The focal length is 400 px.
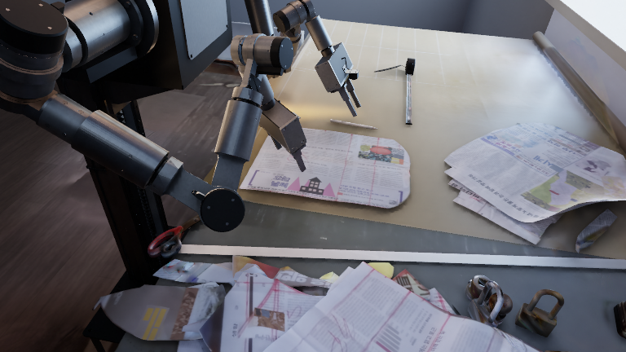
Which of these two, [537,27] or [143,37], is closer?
[143,37]

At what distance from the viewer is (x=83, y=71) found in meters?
0.595

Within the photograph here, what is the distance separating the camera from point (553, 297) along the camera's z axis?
28.83 inches

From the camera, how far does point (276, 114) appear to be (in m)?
0.785

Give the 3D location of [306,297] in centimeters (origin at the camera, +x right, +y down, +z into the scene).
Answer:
(-1.0, 20.9, 68.0)

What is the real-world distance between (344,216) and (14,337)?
152.5 cm

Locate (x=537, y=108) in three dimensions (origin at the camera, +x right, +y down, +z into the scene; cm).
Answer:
(75.7, -22.7, 134.0)

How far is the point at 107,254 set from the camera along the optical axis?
6.294ft

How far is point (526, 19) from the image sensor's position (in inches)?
85.48

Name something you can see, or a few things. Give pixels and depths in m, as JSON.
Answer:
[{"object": "long metal ruler", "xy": [189, 248], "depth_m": 0.785}, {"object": "red handled scissors", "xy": [157, 252], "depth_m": 0.770}, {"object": "newspaper strip", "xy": [592, 227], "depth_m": 0.874}, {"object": "paper scrap", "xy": [158, 304], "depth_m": 0.672}]

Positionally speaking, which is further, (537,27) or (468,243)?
(537,27)

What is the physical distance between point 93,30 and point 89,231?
1750 millimetres

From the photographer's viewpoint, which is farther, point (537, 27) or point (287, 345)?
point (537, 27)

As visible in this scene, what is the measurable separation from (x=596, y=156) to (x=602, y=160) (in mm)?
21

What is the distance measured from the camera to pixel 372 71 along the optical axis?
1.537m

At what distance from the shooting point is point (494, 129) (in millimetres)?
1214

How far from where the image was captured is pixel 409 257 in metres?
0.788

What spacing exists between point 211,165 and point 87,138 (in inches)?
78.97
